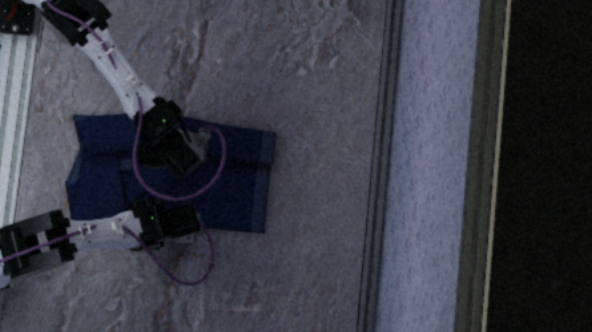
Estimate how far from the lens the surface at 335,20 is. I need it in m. 3.16 metres
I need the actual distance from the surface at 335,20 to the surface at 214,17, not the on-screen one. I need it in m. 0.25 metres
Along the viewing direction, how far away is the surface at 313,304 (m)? 3.06 metres
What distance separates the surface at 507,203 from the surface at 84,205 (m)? 1.31 metres
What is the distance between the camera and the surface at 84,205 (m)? 3.04 metres
